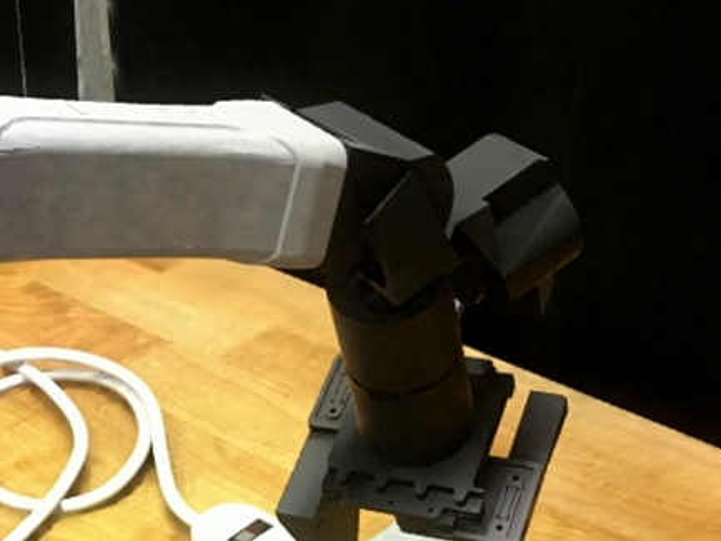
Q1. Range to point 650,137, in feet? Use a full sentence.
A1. The camera is separated from point 650,137 by 4.2 ft.

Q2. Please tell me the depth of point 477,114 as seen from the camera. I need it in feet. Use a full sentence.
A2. The depth at point 477,114 is 4.5 ft.

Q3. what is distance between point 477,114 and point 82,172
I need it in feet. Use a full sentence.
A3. A straight line from point 477,114 to point 82,172 would be 2.4 ft long.

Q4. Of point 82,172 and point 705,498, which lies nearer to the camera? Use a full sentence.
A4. Of point 82,172 and point 705,498, nearest the camera position is point 82,172.

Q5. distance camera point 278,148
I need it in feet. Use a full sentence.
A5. From the viewpoint of this photo, point 278,148 is 2.3 ft away.

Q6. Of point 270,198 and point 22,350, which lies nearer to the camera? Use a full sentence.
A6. Between point 270,198 and point 22,350, the one closer to the camera is point 270,198.

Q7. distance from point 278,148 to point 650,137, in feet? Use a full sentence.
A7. The actual distance between point 278,148 and point 650,137 is close to 2.0 ft.

